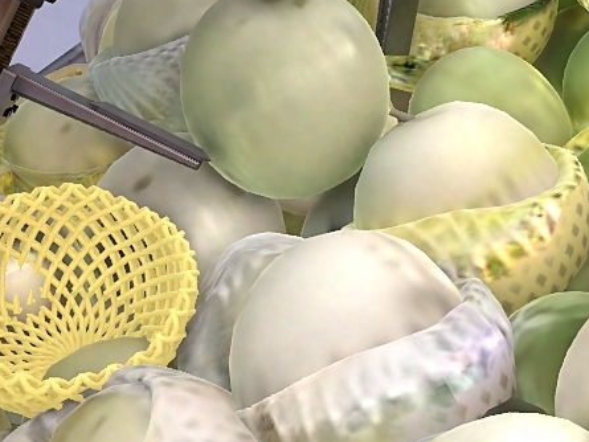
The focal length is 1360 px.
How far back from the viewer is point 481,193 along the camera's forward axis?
22.08 inches

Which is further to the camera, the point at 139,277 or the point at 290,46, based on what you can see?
the point at 139,277

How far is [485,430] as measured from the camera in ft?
1.335

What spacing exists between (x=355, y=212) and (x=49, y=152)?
20.8 cm

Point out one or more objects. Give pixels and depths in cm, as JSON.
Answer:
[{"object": "yellow foam net sleeve", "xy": [170, 295], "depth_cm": 60.8}, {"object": "pale green melon", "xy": [283, 107], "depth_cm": 59.1}]

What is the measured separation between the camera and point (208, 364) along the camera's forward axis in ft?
1.855

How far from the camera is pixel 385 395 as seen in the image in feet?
1.549

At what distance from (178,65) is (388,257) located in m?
0.220

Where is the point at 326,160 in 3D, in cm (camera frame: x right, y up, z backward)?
(1.4, 2.7, -60.7)

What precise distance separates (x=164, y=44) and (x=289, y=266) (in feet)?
0.708

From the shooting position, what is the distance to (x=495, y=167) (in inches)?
22.30

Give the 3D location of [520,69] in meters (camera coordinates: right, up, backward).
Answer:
(0.110, 0.074, -0.656)

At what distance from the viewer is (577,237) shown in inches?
22.29

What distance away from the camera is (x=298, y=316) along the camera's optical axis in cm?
49.9

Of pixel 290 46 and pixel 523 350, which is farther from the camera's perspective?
pixel 290 46

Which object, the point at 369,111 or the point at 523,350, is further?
the point at 369,111

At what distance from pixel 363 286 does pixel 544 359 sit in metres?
0.073

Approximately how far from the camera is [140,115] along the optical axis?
71.1 cm
